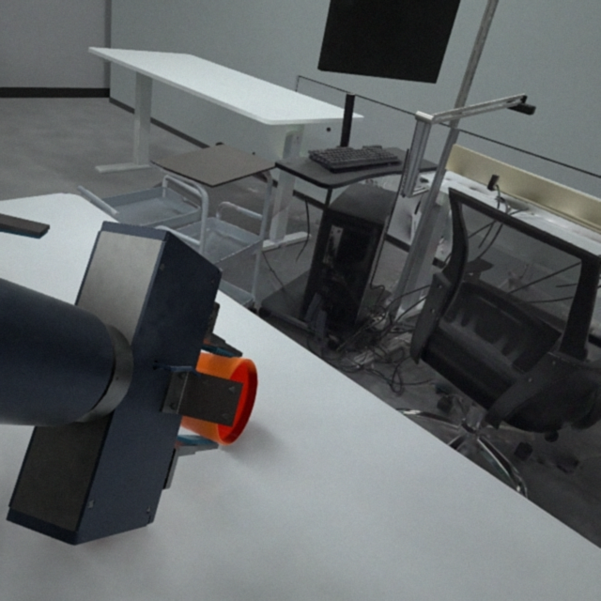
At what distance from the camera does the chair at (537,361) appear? Approx. 135 cm
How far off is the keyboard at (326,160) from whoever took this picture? Approx. 176 cm
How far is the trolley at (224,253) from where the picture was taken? Approx. 201 cm
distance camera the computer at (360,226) Approx. 196 cm
